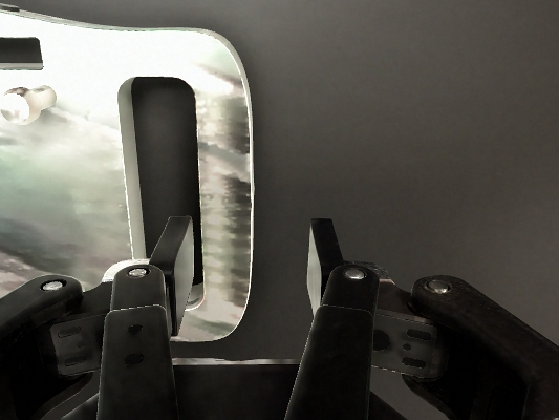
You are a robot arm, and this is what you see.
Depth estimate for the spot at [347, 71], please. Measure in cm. ~20.0 cm.
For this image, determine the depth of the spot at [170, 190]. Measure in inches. ~8.5 in.
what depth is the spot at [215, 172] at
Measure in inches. ~7.6 in.
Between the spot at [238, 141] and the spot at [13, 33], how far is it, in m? ~0.086 m.
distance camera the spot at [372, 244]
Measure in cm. ~22.8 cm.
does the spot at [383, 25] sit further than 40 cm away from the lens No.
